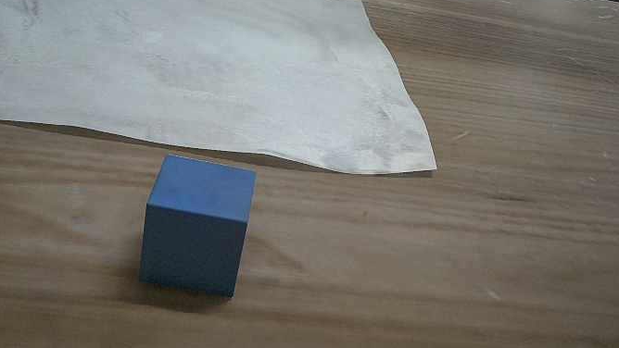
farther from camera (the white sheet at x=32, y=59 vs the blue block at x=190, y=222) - The white sheet
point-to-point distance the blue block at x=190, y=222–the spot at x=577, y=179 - 18.3 cm
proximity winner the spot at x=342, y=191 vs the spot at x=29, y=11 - The spot at x=342, y=191
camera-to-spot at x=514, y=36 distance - 44.8 cm
